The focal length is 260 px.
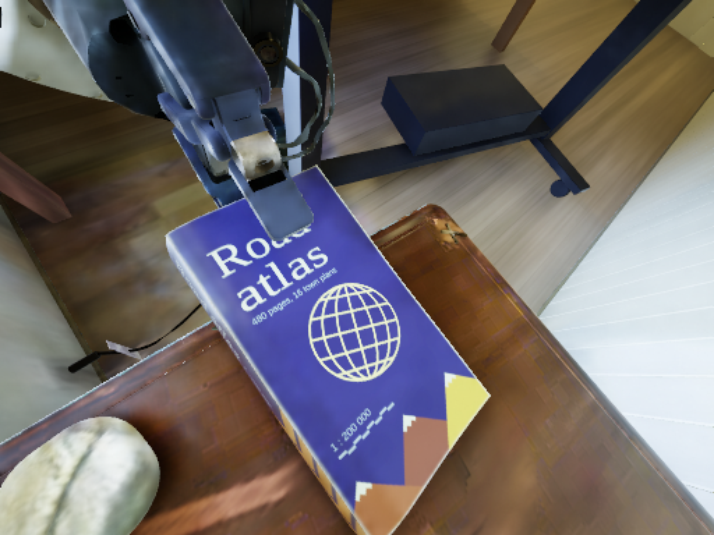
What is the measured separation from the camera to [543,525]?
0.552 feet

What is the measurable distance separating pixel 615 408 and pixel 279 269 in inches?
11.25

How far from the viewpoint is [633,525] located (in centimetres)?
17.8

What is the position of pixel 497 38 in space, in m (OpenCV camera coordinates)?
(0.763, -1.250, 1.417)

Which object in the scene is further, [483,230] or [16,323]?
[483,230]

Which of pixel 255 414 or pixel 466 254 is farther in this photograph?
pixel 466 254

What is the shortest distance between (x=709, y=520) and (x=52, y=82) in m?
0.550

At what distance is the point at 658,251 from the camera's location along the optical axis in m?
0.677

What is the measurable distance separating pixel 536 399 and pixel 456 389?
0.088 meters

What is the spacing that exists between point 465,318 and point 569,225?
3.755ft

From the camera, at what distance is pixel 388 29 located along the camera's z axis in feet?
4.264

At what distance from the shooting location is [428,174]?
3.234 feet

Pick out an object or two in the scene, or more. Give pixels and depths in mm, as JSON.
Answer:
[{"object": "book", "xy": [324, 337], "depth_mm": 148}]

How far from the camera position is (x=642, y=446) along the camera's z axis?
20.2 centimetres

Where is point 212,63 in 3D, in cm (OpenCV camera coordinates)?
(-4.7, -6.7, 8.5)

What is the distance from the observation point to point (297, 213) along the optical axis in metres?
0.115

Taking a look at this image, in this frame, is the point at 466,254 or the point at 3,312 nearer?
the point at 466,254

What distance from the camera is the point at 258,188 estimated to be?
115 millimetres
